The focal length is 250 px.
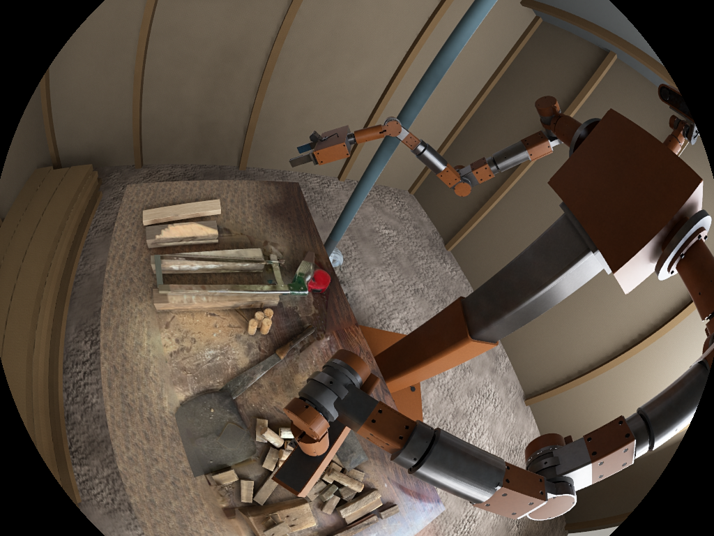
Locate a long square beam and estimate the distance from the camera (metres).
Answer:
[171, 304], 0.436 metres

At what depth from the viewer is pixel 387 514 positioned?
0.366m

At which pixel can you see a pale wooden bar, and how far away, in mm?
(167, 213), 564 mm

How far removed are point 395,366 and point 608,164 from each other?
0.857 metres

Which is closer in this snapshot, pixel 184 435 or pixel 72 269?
pixel 184 435

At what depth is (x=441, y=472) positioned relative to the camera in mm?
167

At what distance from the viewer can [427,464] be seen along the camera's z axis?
173mm

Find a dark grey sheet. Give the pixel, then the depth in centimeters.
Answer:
(204,442), 33.8 centimeters

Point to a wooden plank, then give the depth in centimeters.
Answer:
[213, 266], 54.4 centimeters

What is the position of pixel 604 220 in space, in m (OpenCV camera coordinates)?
(0.451, -0.086, 0.298)

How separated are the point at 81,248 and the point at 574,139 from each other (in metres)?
2.244

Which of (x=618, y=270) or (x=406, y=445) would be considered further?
(x=618, y=270)

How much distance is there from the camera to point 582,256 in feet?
1.164

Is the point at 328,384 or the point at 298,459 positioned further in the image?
the point at 298,459

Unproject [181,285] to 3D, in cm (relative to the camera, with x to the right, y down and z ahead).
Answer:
(-38.1, 3.9, 45.9)

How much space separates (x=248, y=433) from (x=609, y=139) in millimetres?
938

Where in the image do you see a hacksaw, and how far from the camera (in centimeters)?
[305,276], 63.1 centimeters

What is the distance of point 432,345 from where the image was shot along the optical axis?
27.65 inches

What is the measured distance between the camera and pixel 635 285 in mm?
300

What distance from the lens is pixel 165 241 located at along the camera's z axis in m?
0.516

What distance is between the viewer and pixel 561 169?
15.91 inches

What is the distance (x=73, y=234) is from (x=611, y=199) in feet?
7.040
